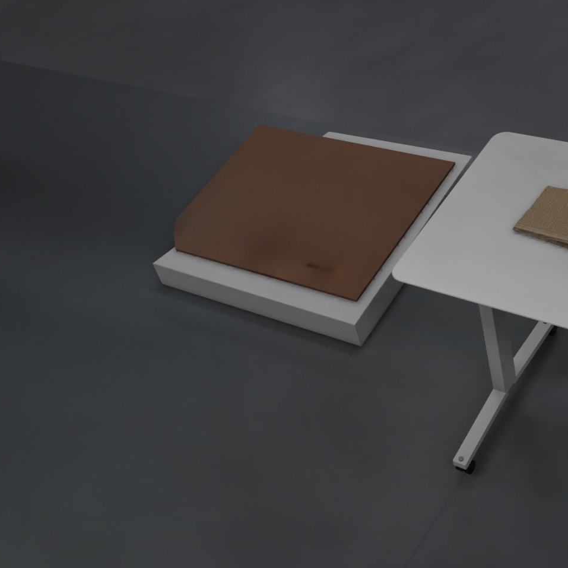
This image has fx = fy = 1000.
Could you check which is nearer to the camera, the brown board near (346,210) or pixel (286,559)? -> pixel (286,559)
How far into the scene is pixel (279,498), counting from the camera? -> approx. 3.02 m
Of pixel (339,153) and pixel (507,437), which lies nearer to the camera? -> pixel (507,437)
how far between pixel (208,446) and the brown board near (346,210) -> approx. 1.03 m
